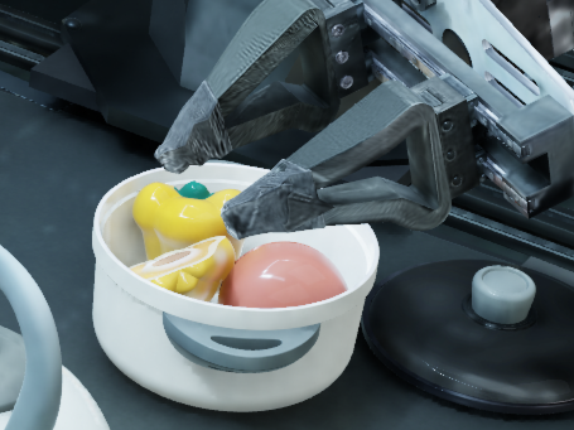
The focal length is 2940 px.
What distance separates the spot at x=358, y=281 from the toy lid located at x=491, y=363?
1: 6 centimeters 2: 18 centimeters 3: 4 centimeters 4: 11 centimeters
1
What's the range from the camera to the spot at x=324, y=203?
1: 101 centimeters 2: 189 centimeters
1
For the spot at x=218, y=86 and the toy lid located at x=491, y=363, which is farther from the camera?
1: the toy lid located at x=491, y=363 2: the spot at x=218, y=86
1
